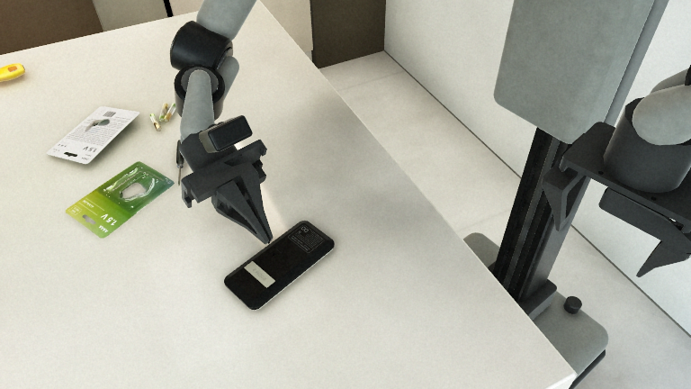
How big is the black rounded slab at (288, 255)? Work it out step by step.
True span ≈ 12.6 cm
Endpoints: (236, 297), (320, 230)
Apparent span = √((320 − 236)² + (297 − 230)²) = 107 px
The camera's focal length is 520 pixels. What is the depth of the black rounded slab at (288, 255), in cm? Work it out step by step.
Depth = focal length × true span ÷ apparent span = 520 × 12.6 ÷ 107 = 61.2 cm
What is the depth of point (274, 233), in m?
0.646
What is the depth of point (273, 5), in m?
2.274
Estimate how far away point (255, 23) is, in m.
1.027
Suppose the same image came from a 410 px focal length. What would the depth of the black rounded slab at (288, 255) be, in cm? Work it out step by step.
Depth = focal length × true span ÷ apparent span = 410 × 12.6 ÷ 107 = 48.3 cm
